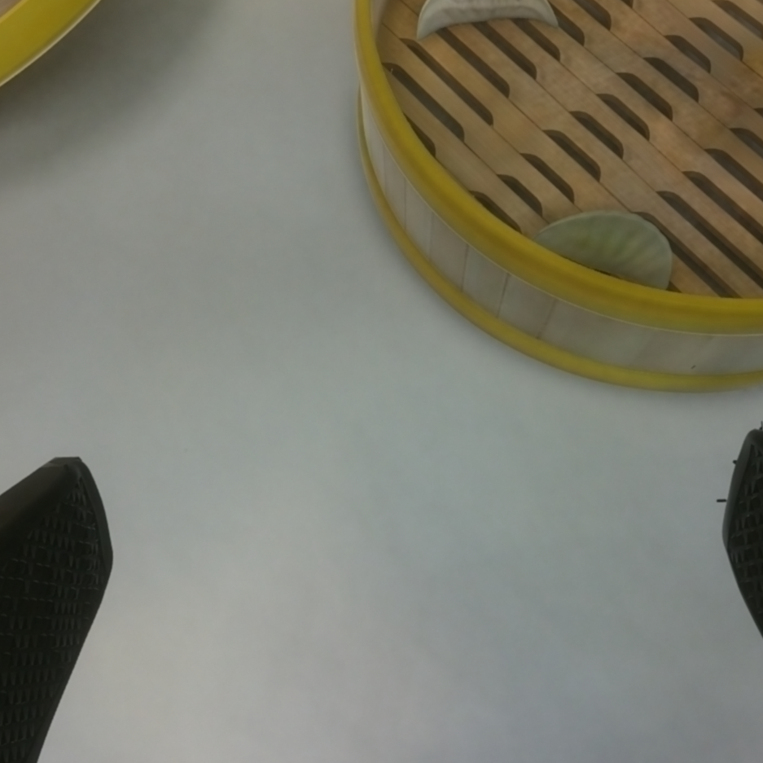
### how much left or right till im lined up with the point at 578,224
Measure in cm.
It's 7.0 centimetres to the right.

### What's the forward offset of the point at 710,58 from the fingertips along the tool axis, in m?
Estimated 0.249 metres.

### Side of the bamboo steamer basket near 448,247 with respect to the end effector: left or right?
My answer: right.

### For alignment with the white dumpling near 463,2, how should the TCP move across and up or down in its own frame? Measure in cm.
The sideways and vertical offset from the gripper's axis to the white dumpling near 463,2 is 3.2 centimetres to the right and 6.3 centimetres up.

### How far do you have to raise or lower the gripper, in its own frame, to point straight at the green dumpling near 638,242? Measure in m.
For the arm to point straight at the green dumpling near 638,242, its up/down shift in the gripper's frame is 0.013 metres down.

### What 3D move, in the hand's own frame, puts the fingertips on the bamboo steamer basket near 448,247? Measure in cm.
Using the gripper's own axes, the move from the fingertips to the bamboo steamer basket near 448,247 is 2.2 centimetres to the right, 1.6 centimetres down and 17.5 centimetres forward.

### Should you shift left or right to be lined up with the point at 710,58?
Going by the photo, right.

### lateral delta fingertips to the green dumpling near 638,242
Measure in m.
0.091 metres to the right to line up with the green dumpling near 638,242.

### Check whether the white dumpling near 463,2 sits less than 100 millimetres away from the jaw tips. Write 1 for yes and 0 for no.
0

